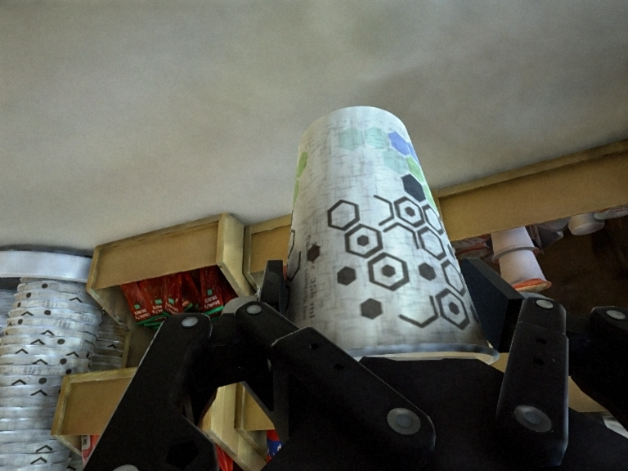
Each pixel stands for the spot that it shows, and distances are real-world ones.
Quick check: how far is the spot at [174, 330] from the spot at [143, 195]? Answer in a sentence.
=> They're about 9.7 in apart.
Guess how far the spot at [313, 78] is from the lens. Answer in a sentence.
=> It's roughly 8.5 in from the lens.
Length of the straight line joining the spot at [163, 440] and the spot at [313, 78]? Tell me briefly.
=> Around 7.8 in.
How far is the spot at [553, 292] away from the spot at [520, 11]? Answer in a sentence.
=> It's about 11.8 in.
Give me the range from the camera to the spot at [11, 449]. Tell me briefly.
=> Looks like 12.9 in.
Could you estimate how far the spot at [553, 292] is from the camera? Answer in a sentence.
=> Its depth is about 15.1 in.
From this vantage point, how far off is the spot at [143, 195]? Answer in a sentence.
=> Its depth is about 12.5 in.
Determine whether the spot at [163, 440] or the spot at [174, 330] is closer to the camera. Answer in a sentence.
=> The nearer one is the spot at [163, 440].
